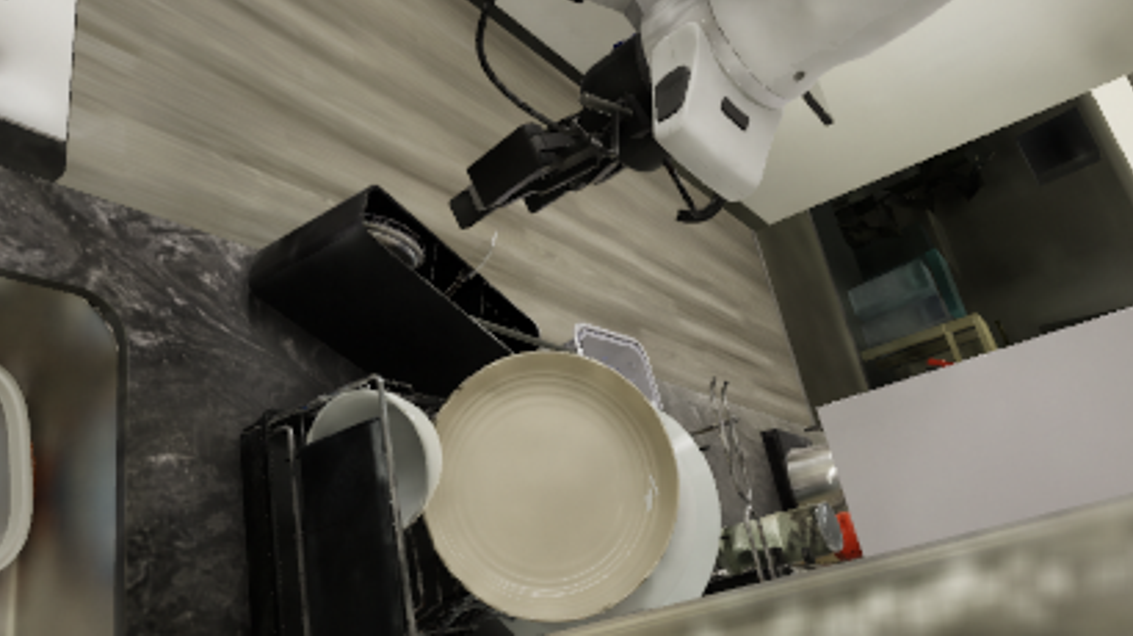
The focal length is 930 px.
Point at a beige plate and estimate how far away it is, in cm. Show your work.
Location: (554, 535)
Edges: (551, 351), (551, 622)
Apparent size = 622 - 351 = 271 px
Physical size ≈ 22.6 cm
Distance = focal length · physical size / apparent size = 930 · 22.6 / 271 = 77.6 cm
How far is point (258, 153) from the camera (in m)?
2.273
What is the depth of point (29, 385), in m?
0.784
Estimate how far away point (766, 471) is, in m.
1.877
